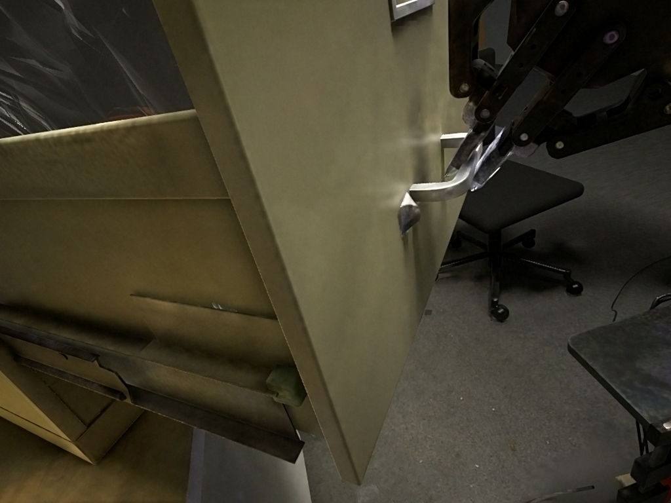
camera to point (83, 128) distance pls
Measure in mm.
138
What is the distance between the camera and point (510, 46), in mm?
200
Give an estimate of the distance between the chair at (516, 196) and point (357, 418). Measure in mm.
1527
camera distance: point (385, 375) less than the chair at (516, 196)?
yes
